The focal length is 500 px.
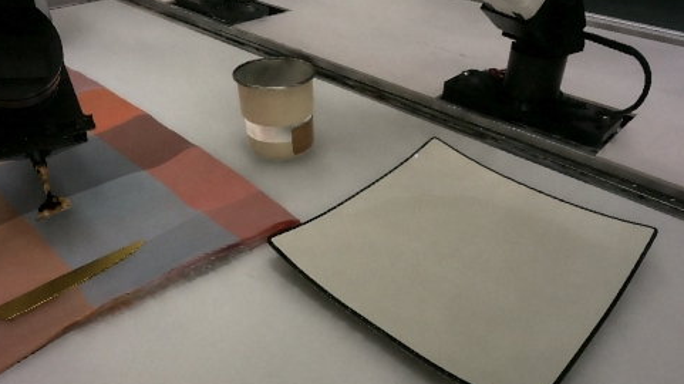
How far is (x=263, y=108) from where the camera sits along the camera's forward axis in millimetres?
478

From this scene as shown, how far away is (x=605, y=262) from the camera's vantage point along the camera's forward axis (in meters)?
0.365

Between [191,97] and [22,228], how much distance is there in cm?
27.3

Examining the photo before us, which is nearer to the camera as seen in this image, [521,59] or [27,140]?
[27,140]

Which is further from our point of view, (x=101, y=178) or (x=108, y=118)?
(x=108, y=118)

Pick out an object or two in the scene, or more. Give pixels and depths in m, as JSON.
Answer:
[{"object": "fork", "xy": [47, 208], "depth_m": 0.410}, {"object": "white square plate", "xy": [484, 253], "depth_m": 0.384}, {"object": "cream cup", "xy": [287, 80], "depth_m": 0.536}]

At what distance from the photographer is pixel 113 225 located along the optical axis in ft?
1.396

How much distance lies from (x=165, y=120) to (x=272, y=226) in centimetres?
25.7

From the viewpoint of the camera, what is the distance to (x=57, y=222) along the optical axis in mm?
429

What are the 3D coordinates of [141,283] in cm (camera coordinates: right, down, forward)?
(-14.0, 6.5, 35.9)

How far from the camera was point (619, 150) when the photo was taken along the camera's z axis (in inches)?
20.20

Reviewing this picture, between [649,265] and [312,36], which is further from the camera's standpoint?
[312,36]

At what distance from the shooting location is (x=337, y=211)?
0.419m

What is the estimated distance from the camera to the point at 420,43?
79.0cm

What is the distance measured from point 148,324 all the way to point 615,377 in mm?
301

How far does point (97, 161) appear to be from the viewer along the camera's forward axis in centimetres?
51.0

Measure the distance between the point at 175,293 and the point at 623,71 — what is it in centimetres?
65.4

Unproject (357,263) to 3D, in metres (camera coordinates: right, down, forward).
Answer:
(0.012, 0.054, 0.373)
